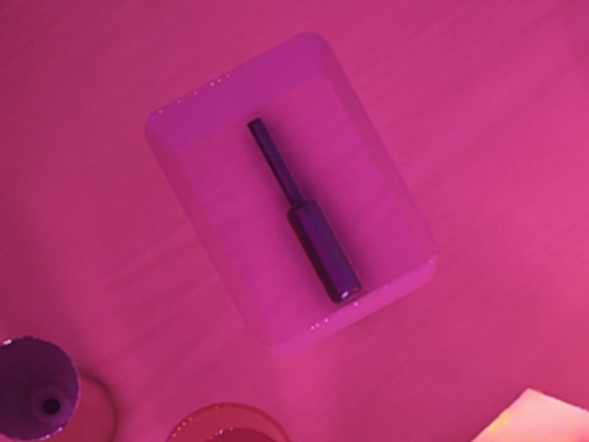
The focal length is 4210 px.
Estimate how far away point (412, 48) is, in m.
2.124
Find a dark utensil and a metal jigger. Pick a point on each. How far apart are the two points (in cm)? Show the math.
Dark utensil: pixel (331, 269), depth ≈ 209.0 cm
Metal jigger: pixel (30, 410), depth ≈ 200.9 cm
Gap across the image ≈ 15.4 cm
Depth gap = 209.0 - 200.9 = 8.1 cm
Straight-line distance = sqrt(gap across the image^2 + depth gap^2) = sqrt(15.4^2 + 8.1^2) = 17.4 cm
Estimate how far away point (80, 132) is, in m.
2.119
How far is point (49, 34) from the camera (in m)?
2.125
